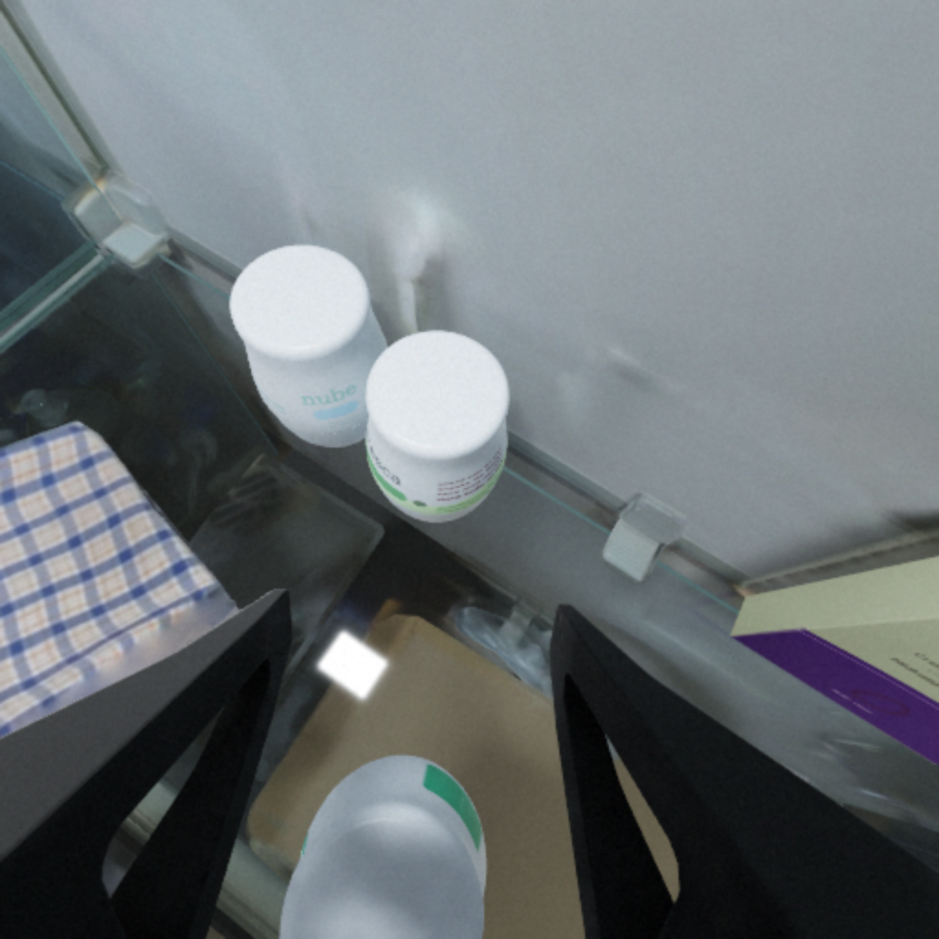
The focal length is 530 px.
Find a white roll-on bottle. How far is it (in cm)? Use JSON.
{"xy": [411, 455], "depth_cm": 16.4}
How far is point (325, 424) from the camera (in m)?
0.208
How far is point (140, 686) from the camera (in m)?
0.072
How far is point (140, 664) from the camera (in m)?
0.204
